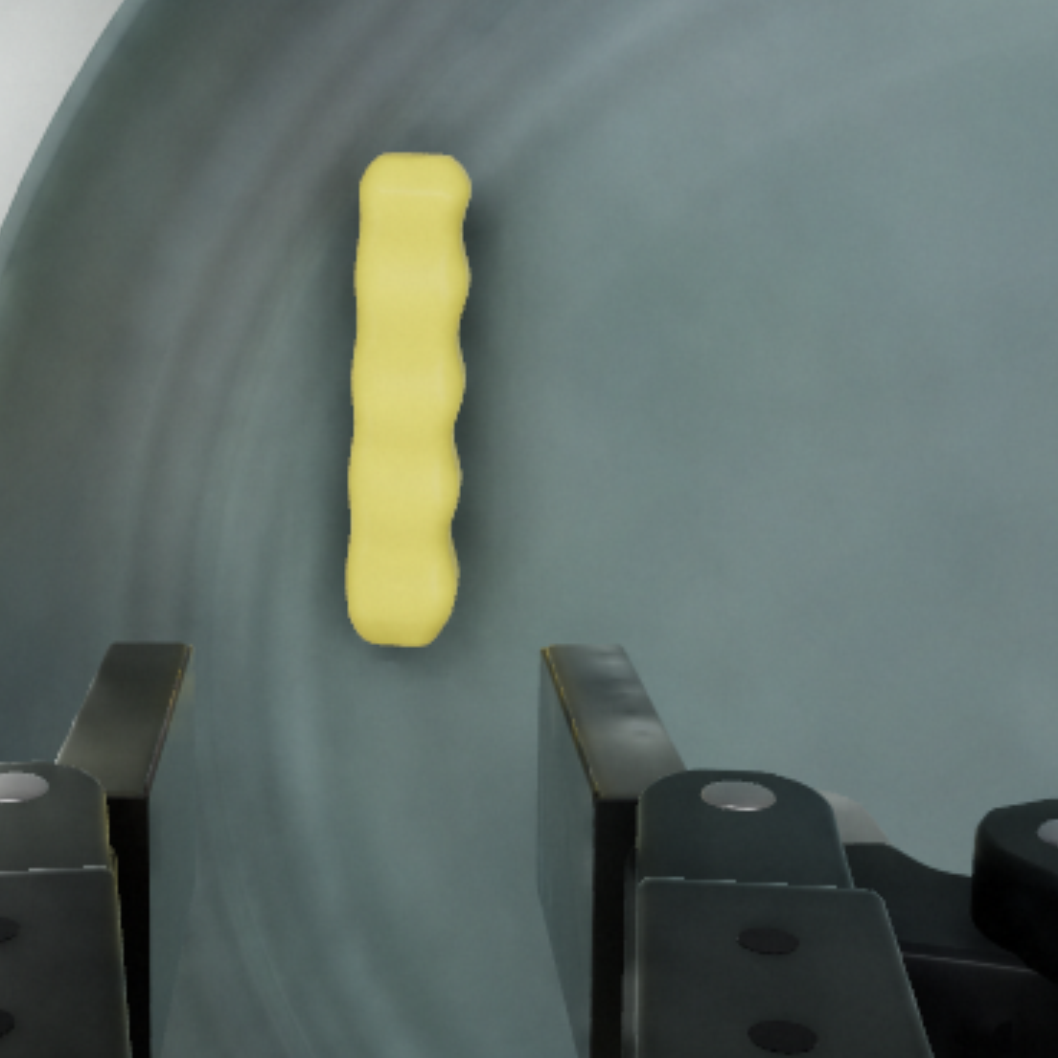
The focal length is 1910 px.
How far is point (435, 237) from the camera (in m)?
0.20
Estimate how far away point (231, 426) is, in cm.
21.3
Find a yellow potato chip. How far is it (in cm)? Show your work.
Position in the image: (398, 481)
Opposite edges: (400, 646), (415, 152)
Size in pixels = sqrt((415 - 400)**2 + (646 - 152)**2) = 494 px
Physical size ~ 5.3 cm
Distance from the camera = focal length * physical size / size in pixels = 1910 * 5.3 / 494 = 20.5 cm
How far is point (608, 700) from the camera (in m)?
0.14
